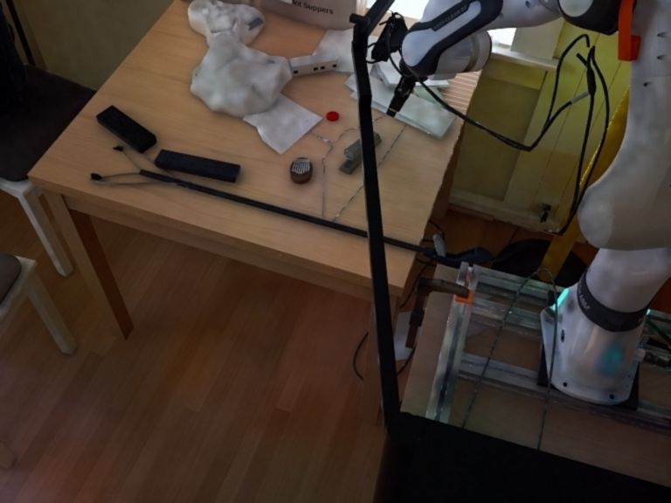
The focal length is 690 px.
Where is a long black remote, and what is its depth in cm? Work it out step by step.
Location: (170, 163)
Opposite edges: (156, 157), (239, 174)
Apparent size = √((239 − 156)² + (174 − 157)²) = 85 px
Real size ≈ 19.7 cm
Depth = focal length × real size ÷ apparent size = 690 × 19.7 ÷ 85 = 159.9 cm
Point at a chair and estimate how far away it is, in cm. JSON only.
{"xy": [25, 279], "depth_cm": 177.8}
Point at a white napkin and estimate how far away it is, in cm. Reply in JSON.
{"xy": [285, 130], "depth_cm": 168.9}
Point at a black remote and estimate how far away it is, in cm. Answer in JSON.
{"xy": [128, 134], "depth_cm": 163.6}
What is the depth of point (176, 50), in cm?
186.8
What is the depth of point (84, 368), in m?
2.122
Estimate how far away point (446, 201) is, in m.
2.422
